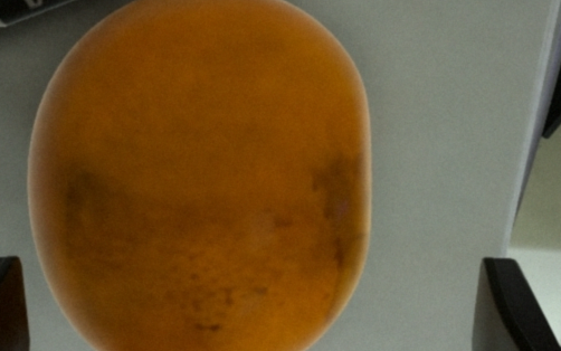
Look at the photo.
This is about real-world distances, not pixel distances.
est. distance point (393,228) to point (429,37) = 6 cm
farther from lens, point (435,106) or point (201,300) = point (435,106)
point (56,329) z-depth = 26 cm
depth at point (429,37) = 23 cm
